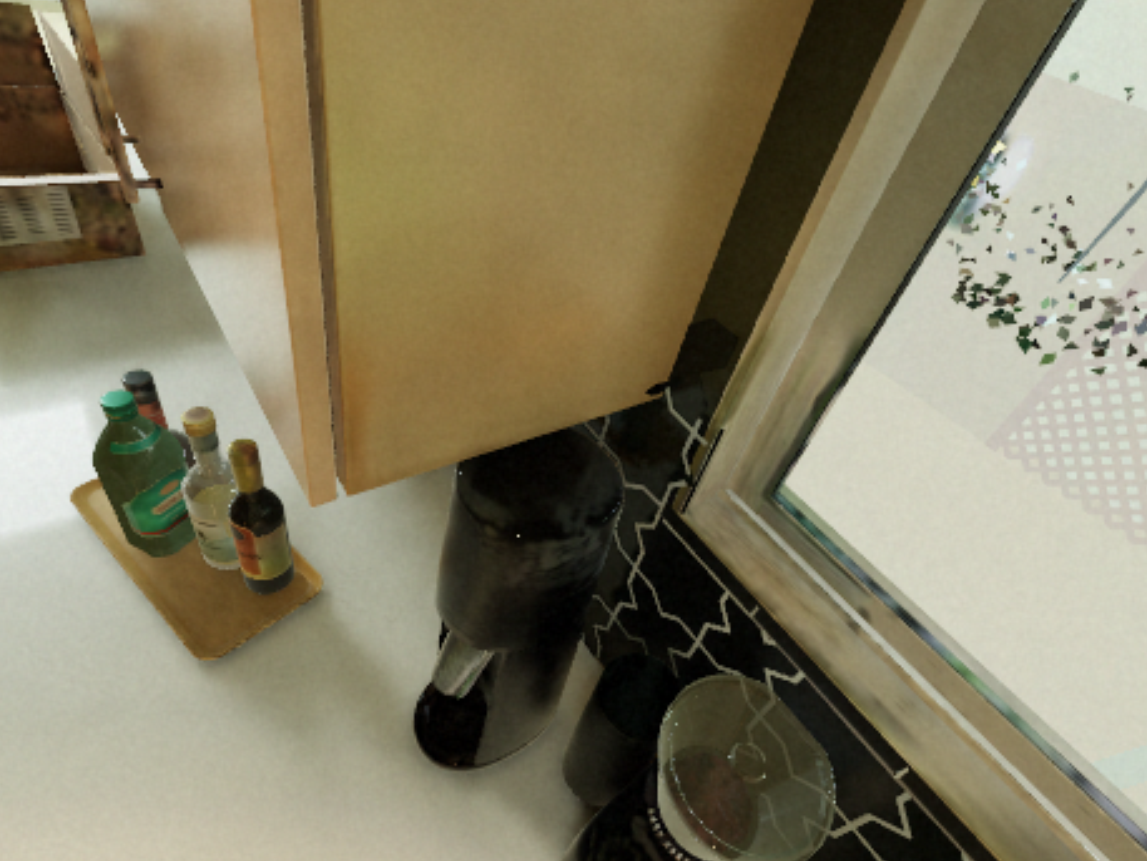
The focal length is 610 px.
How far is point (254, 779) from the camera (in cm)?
65.4
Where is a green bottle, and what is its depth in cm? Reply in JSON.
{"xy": [141, 500], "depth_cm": 72.8}
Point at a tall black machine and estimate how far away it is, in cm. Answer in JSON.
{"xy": [535, 566], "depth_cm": 46.3}
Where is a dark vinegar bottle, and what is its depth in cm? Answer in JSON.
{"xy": [257, 553], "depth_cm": 73.9}
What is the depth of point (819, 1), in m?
0.382
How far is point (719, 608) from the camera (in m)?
0.613
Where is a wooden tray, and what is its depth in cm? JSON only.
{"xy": [217, 613], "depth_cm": 76.7}
